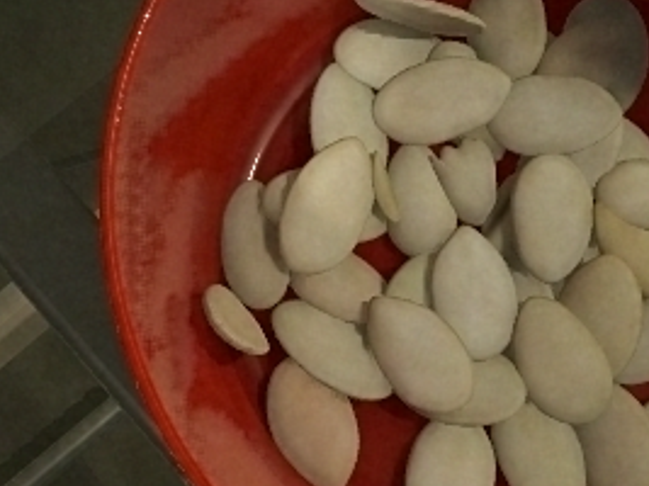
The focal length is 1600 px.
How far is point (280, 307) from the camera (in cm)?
23.1
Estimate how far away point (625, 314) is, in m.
0.225
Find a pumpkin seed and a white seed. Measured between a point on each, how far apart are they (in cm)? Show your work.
Pumpkin seed: at (616, 436), depth ≈ 22.3 cm
White seed: at (545, 334), depth ≈ 22.5 cm
Offset across the image ≈ 1.7 cm
Depth offset = 22.5 - 22.3 = 0.2 cm
Distance = √(offset across the image² + depth offset²) = √(1.7² + 0.2²) = 1.7 cm
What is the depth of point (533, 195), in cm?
23.0
